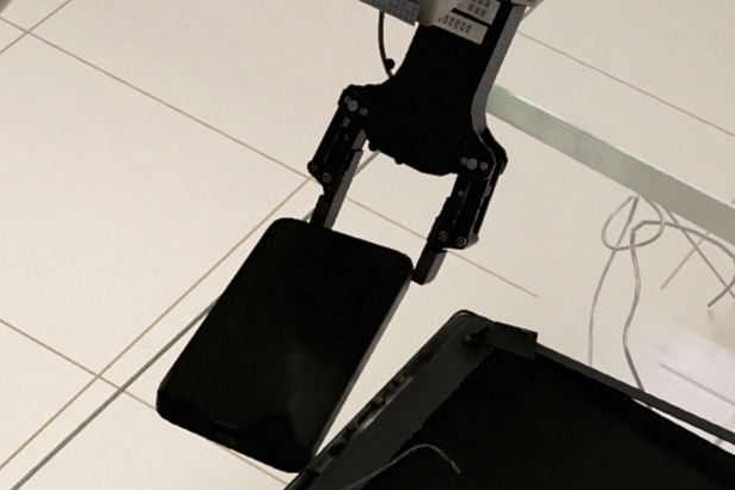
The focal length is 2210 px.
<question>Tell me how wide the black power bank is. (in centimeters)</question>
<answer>8.3 centimetres</answer>
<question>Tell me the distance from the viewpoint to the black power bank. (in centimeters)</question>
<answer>107.3 centimetres</answer>
